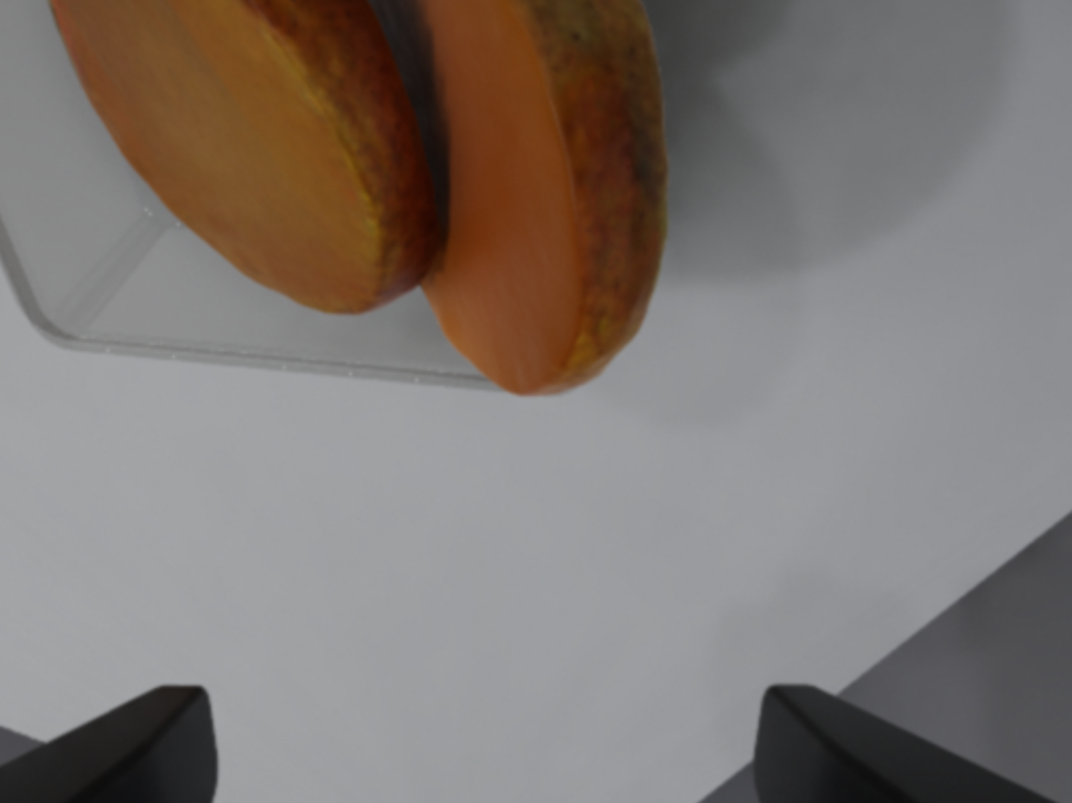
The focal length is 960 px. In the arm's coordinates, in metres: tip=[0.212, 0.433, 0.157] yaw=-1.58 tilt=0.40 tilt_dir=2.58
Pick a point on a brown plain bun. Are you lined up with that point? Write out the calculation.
Brown plain bun: at (299, 197)
Going straight down, the gripper lands at: (598, 247)
Error right in the picture ≈ -0.061 m
Error up in the picture ≈ -0.016 m, ignoring height (the point only appears above the landing spot because of the viewpoint)
Picture right, in the arm's axes = (cos(yaw), sin(yaw)) = (cos(-1.58), sin(-1.58)) = (-0.009, -1.000)
Picture up, in the arm's axes = (-sin(yaw), cos(yaw)) = (1.000, -0.009)
Move = error right · picture right + error up · picture up = -0.061 · (-0.009, -1.000) + (-0.016) · (1.000, -0.009) = (-0.015, 0.061) m
Target = tip + move = (0.212, 0.433) + (-0.015, 0.061) = (0.197, 0.494) m
Length of the move = √((-0.015)² + 0.061²) = 0.063 m
Lined up (within 0.02 m)? 0.063 ≥ 0.02, so no
